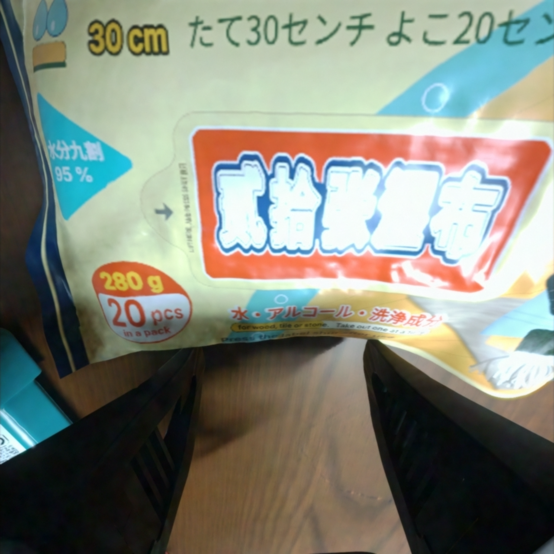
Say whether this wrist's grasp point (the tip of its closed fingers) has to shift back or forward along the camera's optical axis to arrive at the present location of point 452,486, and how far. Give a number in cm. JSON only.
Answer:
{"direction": "back", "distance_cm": 5.6}

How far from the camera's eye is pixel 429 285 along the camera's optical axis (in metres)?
0.076

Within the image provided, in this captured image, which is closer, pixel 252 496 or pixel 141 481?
pixel 141 481

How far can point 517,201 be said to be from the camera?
0.061 meters

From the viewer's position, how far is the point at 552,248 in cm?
6.3

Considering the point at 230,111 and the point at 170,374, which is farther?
the point at 170,374

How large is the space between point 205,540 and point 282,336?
0.232 m

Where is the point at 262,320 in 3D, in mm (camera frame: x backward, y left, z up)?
(-91, 5, -16)

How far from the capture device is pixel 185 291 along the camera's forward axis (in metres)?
0.084

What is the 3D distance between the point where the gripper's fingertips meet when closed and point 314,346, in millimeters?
23

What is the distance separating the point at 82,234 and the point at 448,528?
0.418 feet

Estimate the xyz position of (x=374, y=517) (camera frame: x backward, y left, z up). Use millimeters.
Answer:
(-192, -76, -188)

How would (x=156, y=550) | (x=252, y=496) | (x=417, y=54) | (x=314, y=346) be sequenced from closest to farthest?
(x=417, y=54) → (x=156, y=550) → (x=314, y=346) → (x=252, y=496)

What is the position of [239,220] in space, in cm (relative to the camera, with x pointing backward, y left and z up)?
(-7.2, 1.1, 1.7)

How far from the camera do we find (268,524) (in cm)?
19.6

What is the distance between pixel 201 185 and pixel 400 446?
0.358 feet

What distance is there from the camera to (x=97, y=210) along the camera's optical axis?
0.070 meters

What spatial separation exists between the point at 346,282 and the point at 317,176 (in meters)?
0.035

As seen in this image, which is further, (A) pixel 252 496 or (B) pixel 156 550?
(A) pixel 252 496

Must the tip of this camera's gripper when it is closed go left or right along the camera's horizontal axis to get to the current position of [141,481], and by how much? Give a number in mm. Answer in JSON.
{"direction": "left", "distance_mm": 43}

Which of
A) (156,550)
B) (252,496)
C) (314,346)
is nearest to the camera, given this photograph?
(156,550)

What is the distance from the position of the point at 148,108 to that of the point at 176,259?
40mm

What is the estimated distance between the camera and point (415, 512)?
0.078 metres

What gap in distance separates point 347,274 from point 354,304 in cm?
1.3

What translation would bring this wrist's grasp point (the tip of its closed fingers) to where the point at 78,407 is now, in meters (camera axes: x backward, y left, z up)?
(-0.033, 0.125, -0.047)

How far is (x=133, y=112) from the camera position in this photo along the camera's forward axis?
6.2 cm

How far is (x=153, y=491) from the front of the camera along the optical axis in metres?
0.073
